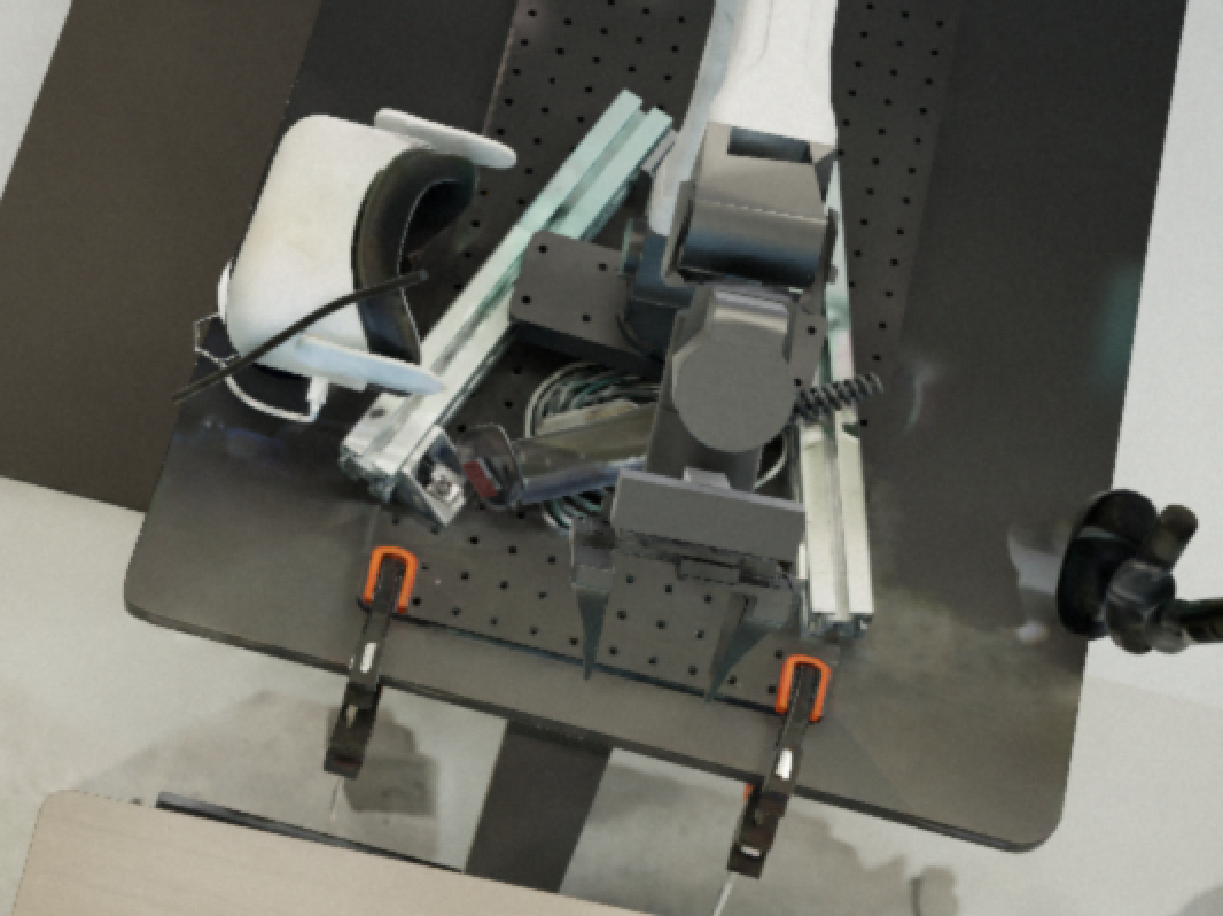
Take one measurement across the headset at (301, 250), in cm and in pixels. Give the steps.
Actual span ~ 19.1 cm
Opposite edges: (225, 331), (426, 120)
Apparent span = sqrt((426 - 225)**2 + (331 - 120)**2) = 291 px
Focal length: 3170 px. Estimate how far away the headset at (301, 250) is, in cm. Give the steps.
Depth = focal length * actual span / apparent span = 3170 * 19.1 / 291 = 208.1 cm
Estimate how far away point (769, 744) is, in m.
1.972
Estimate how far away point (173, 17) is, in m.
3.043
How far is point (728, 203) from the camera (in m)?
1.559
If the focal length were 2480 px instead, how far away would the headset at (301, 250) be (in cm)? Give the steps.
Depth = focal length * actual span / apparent span = 2480 * 19.1 / 291 = 162.8 cm
